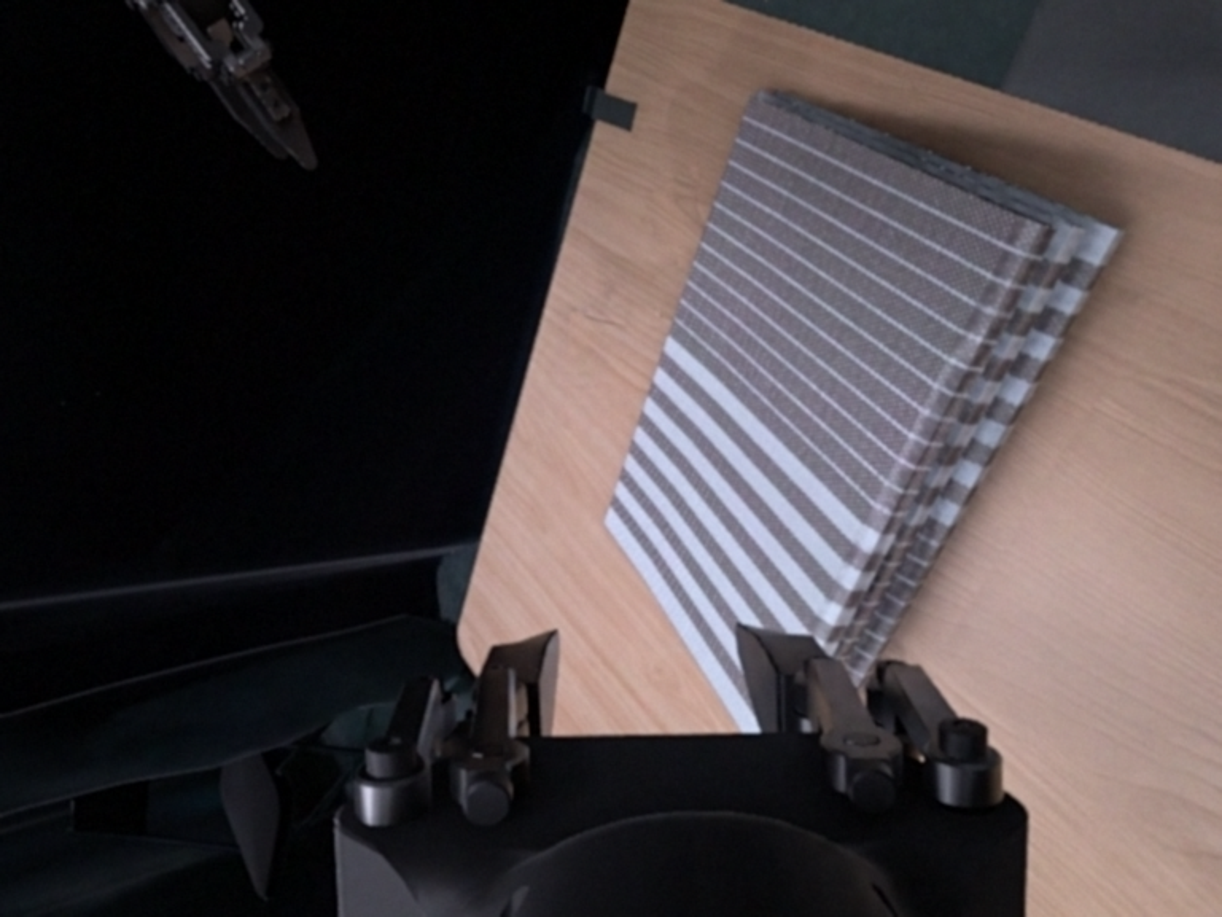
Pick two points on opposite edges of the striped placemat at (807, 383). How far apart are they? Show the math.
Physical size ≈ 30.1 cm
Opposite edges: (691, 654), (904, 160)
Size in the image = √((904 - 691)² + (654 - 160)²) = 538 px
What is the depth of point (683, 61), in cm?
57.2
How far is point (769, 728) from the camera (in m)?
0.186
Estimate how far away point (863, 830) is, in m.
0.114
